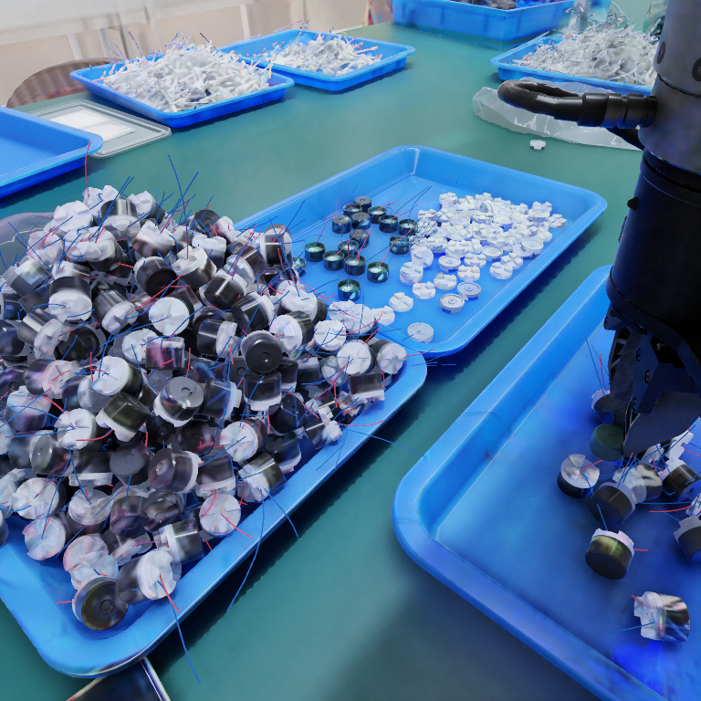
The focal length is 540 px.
1. how far is it the dark green cylinder at (x=600, y=442) to point (x=558, y=391)
In inches, please.
about 3.0 in
2. Find the depth of the dark green cylinder at (x=600, y=442). In inches, please.
about 11.9 in
3. I need to know if the buzzer at (x=258, y=359) is closer than 20 in to the camera. True or false?
true
